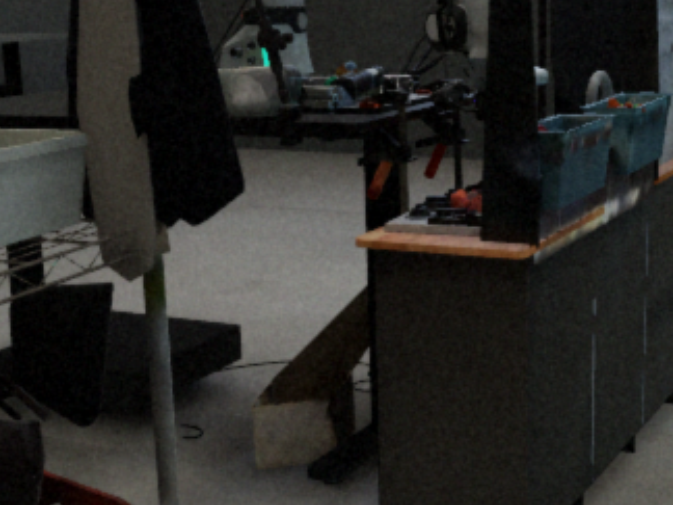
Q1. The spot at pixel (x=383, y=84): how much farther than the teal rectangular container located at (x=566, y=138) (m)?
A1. The spot at pixel (x=383, y=84) sits 0.80 m further back.

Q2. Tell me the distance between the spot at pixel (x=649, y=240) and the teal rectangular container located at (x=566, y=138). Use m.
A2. About 0.72 m.

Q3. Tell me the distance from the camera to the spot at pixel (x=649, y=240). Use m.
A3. Somewhere near 2.55 m.

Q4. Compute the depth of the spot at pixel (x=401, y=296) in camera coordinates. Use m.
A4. Looks like 2.05 m.

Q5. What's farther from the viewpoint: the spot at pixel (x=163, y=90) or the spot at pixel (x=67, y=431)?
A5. The spot at pixel (x=67, y=431) is farther.

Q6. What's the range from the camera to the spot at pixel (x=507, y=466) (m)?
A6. The camera is 2.02 m from the spot at pixel (x=507, y=466).

